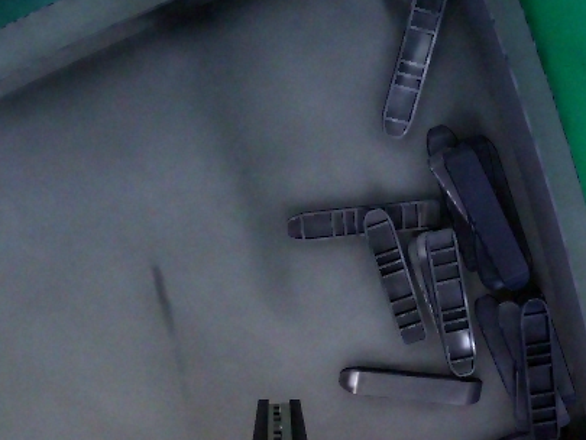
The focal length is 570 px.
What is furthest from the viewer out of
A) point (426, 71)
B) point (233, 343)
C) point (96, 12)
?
point (233, 343)

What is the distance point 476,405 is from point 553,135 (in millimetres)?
116

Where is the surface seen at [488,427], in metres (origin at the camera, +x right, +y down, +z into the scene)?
(0.083, 0.089, 0.244)

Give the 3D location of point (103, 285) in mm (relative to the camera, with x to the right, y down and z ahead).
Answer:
(-77, 27, 230)

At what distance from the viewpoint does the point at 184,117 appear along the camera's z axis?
0.720 ft

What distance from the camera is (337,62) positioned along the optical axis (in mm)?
218

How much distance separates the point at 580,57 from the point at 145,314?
0.202m

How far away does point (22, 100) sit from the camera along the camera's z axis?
0.711ft

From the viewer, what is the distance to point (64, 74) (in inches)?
8.48

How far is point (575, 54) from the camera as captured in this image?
0.766 feet

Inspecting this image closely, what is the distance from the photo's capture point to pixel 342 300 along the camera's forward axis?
23.3 cm

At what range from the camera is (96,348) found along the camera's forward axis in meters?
0.234

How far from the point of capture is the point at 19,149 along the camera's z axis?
22.0cm

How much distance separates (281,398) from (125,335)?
7.1cm

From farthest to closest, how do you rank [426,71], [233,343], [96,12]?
[233,343]
[426,71]
[96,12]

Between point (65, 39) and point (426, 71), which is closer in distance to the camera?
point (65, 39)

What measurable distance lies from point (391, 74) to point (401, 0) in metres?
0.026

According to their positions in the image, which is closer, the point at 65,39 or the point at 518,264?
the point at 65,39

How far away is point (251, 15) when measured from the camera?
214mm

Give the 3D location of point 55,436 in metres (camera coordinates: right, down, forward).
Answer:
(-0.103, 0.094, 0.240)

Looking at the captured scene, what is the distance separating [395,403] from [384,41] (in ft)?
0.479

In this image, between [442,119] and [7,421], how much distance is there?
0.219 meters

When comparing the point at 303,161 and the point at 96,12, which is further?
the point at 303,161
